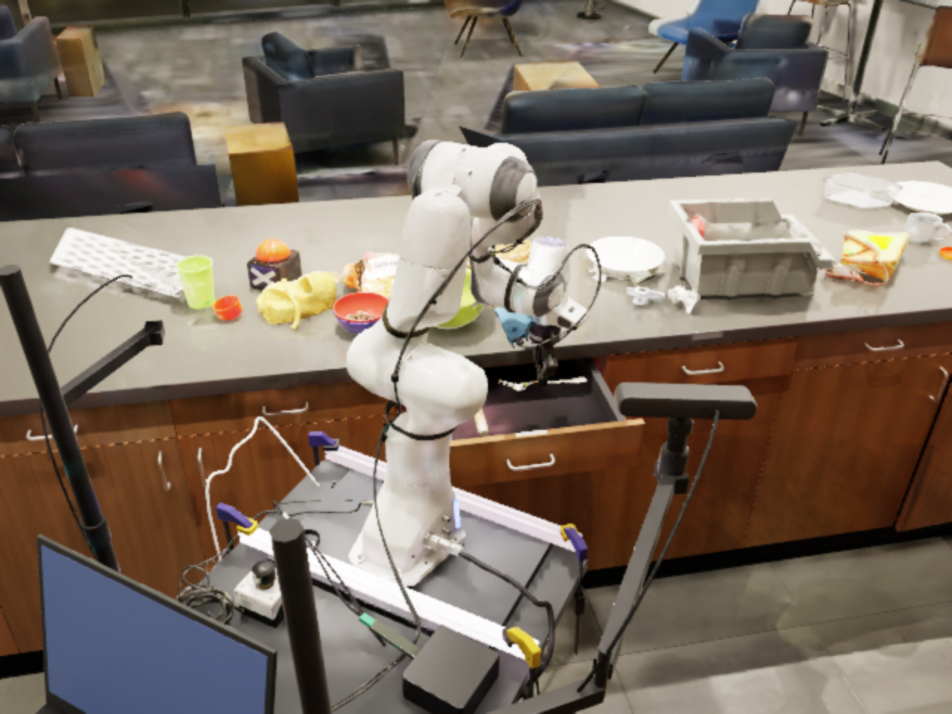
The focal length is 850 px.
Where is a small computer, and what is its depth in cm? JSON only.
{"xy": [460, 689], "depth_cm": 127.3}
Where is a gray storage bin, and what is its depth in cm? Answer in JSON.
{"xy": [769, 256], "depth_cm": 214.7}
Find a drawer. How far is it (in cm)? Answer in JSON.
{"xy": [109, 421], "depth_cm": 190.8}
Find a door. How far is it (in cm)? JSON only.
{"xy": [854, 430], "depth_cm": 240.0}
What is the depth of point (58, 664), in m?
1.176
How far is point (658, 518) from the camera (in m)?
1.079
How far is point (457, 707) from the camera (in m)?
1.248
